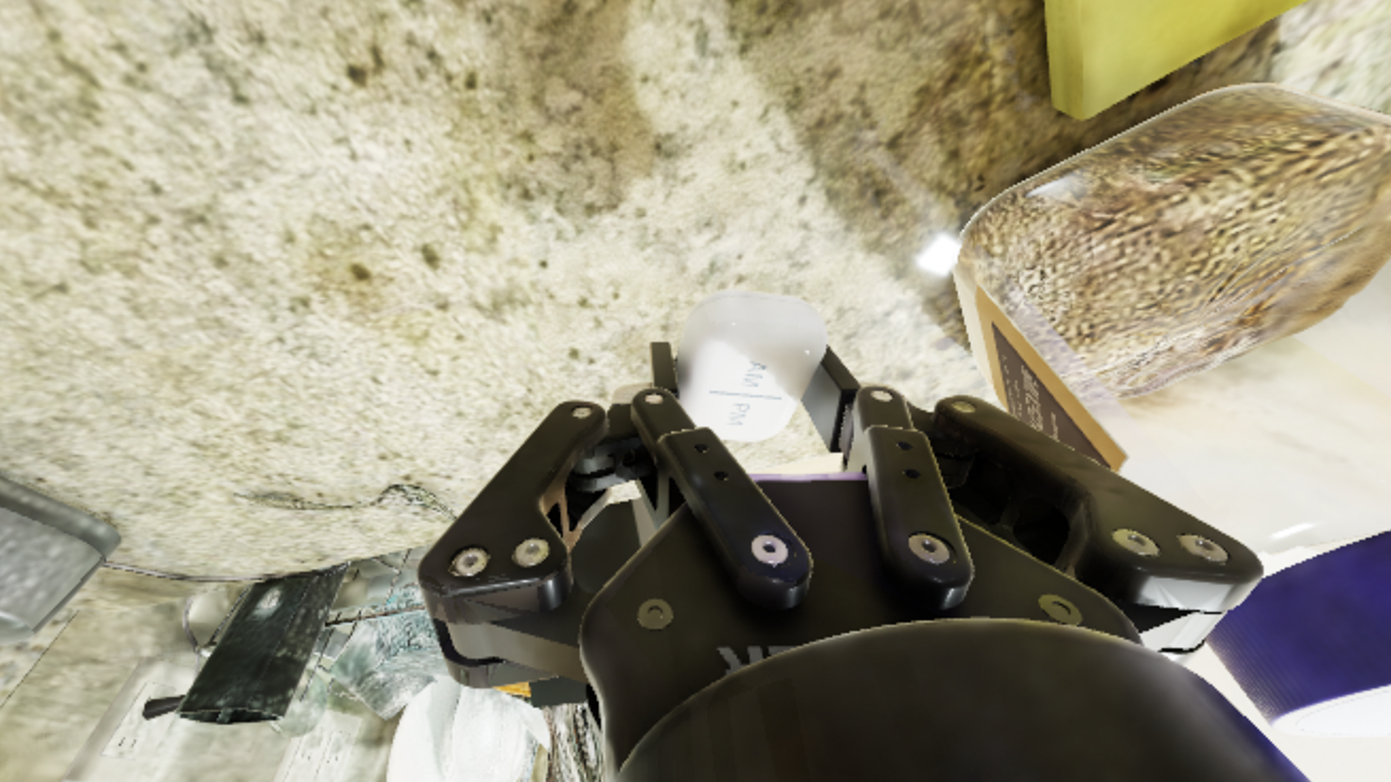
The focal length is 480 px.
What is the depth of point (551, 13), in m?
0.157
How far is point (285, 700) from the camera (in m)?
0.440
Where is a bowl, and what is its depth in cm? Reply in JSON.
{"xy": [495, 732], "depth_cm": 66.7}
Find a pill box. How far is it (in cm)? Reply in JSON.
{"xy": [759, 392], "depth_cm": 15.4}
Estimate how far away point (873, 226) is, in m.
0.211
